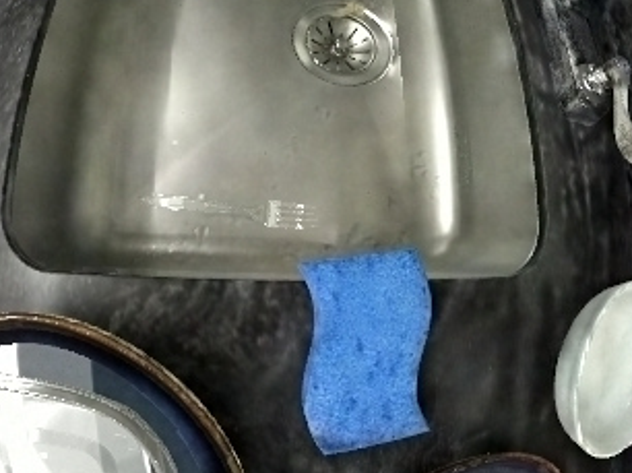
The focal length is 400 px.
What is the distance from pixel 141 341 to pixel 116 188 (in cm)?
20.1

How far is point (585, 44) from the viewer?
10.75 inches

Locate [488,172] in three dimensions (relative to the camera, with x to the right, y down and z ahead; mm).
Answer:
(166, -60, 352)

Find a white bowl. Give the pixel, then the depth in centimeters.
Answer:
[630,331], 26.5 centimeters

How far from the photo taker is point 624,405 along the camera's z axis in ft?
0.82

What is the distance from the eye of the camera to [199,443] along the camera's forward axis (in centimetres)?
18.7

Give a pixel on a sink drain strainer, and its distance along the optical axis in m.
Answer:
(331, 42), 0.437 m

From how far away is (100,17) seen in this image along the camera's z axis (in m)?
0.34

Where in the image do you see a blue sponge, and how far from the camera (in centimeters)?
(348, 391), 21.1 centimeters

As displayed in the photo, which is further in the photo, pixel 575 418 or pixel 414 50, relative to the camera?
pixel 414 50

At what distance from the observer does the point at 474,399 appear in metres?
0.25

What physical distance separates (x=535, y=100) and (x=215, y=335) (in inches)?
11.91

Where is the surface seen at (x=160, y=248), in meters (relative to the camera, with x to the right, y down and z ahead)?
(-0.146, 0.012, 0.352)

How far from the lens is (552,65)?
28.7 cm

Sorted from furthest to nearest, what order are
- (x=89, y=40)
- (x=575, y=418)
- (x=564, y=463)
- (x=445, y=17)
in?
(x=445, y=17) → (x=89, y=40) → (x=564, y=463) → (x=575, y=418)

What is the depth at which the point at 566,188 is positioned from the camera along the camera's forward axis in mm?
280

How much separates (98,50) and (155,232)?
0.21 metres

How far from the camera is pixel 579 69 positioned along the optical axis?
26.6cm

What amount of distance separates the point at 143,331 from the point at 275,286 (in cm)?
8.5
